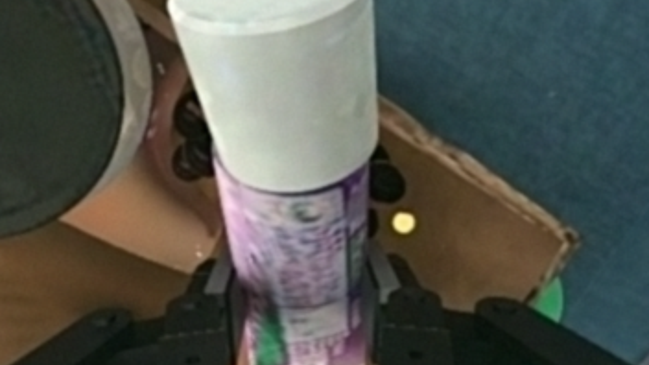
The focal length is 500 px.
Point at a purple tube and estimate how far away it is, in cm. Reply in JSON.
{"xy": [312, 246], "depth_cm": 11.1}
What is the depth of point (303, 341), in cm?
15.7
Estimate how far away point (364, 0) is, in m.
0.08
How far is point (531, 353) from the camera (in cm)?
9.3
